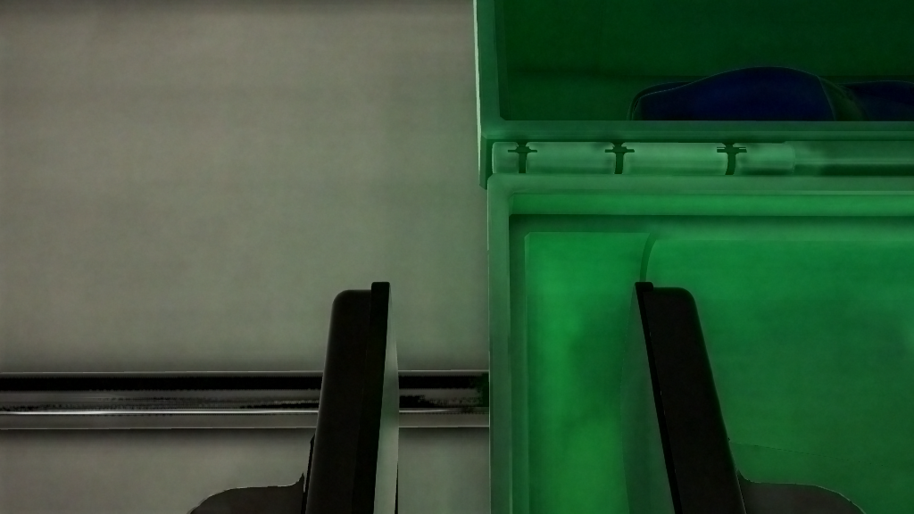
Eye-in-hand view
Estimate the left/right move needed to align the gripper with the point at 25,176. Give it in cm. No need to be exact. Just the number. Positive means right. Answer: -10
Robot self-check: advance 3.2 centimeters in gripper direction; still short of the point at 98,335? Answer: Yes
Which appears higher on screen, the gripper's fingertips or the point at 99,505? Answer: The gripper's fingertips
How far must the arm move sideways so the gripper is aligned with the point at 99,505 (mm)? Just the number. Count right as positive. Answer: -66
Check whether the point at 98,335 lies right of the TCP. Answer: No
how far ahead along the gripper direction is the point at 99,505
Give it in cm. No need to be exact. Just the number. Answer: 1
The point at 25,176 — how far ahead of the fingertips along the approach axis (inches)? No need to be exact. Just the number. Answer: 3
